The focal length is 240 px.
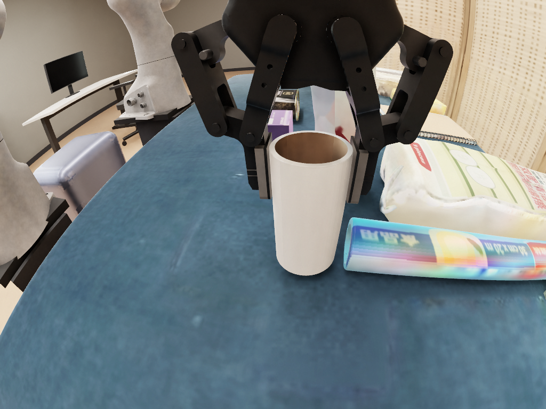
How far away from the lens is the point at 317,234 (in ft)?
0.488

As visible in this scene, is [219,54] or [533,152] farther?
[533,152]

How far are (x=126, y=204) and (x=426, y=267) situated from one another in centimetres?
34.0

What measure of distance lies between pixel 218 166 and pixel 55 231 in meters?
0.276

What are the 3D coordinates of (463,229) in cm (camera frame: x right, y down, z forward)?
(19.3, 2.5, 19.3)

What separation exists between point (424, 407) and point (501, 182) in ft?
0.731

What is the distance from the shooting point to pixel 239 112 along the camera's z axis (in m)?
0.129

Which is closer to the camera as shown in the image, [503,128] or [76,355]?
[76,355]

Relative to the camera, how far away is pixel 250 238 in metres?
0.232

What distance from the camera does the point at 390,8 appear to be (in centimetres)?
7.1

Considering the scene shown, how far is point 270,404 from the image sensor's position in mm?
119

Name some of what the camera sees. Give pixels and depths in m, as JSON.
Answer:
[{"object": "paper tube", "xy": [313, 186], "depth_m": 0.124}, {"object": "blue food wrap box", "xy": [506, 259], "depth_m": 0.139}, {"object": "brown spiral notebook", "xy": [438, 123], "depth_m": 0.441}]

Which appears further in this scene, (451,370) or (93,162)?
(93,162)

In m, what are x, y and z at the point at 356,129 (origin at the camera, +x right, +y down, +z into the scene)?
(0.048, -0.043, 0.129)

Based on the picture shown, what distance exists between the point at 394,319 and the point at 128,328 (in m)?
0.214

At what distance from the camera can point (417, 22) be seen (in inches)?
25.03

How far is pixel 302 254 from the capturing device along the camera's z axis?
16.2 cm

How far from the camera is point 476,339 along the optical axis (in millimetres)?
127
